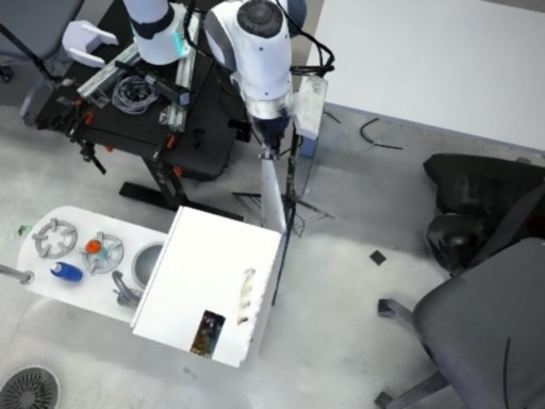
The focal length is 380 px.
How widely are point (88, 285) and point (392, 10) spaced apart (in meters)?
1.37

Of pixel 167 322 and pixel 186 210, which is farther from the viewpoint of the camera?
pixel 186 210

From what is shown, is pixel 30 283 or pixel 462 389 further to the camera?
pixel 30 283

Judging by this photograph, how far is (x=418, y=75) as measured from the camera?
3.904ft

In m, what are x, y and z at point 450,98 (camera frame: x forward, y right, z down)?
(1.159, 0.548, -0.326)

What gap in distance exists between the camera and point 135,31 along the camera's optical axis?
3.556 feet

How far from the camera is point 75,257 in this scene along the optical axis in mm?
1243

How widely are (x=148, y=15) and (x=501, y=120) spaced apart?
1058mm

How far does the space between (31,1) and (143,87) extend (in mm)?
967

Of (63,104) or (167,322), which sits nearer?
(167,322)

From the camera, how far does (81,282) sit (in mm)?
1212

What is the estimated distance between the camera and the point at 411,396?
139.6 centimetres

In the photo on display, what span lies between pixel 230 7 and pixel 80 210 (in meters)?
0.99

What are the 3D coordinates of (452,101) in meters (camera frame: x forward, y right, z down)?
(1.155, 0.552, -0.315)

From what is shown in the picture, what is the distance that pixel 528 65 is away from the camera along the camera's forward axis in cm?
121.7

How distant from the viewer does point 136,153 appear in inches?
43.81

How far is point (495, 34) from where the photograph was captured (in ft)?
4.14
